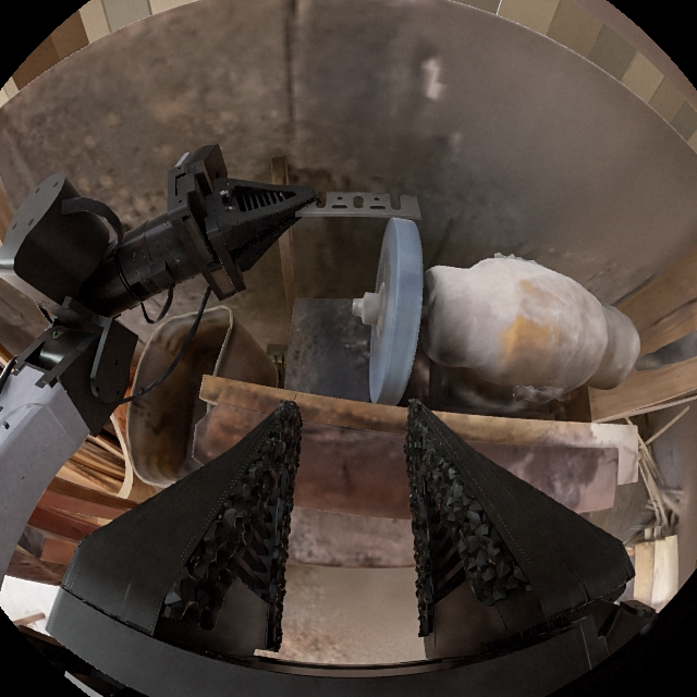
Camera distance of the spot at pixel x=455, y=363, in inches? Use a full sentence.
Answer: From the lens, the spot at pixel x=455, y=363 is about 7.4 in away.
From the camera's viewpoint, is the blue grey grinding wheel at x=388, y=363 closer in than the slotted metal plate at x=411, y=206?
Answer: Yes.
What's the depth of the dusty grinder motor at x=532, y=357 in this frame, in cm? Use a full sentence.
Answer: In this image, the depth of the dusty grinder motor at x=532, y=357 is roughly 16.4 cm.
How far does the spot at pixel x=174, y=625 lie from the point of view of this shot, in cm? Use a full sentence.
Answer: The spot at pixel x=174, y=625 is at a depth of 2.1 cm.
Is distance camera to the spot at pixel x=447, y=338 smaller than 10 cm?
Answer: No.
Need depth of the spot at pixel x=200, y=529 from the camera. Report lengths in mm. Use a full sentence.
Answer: The spot at pixel x=200, y=529 sits 35 mm from the camera.
